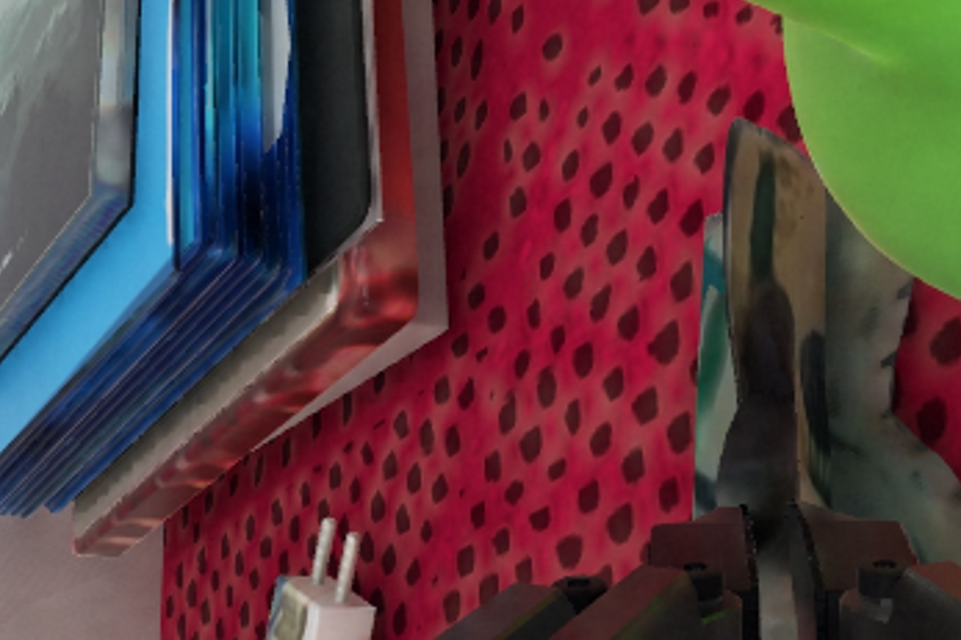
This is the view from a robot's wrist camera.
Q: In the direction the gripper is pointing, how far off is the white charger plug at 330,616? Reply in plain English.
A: Along the tool axis, the white charger plug at 330,616 sits beyond the tool tip by 6.2 inches.
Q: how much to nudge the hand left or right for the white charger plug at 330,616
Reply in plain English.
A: The lateral offset of the white charger plug at 330,616 from the gripper fingertips is 4.3 inches to the left.
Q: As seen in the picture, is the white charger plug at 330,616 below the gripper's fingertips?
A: Yes.
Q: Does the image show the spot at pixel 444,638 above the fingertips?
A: No.
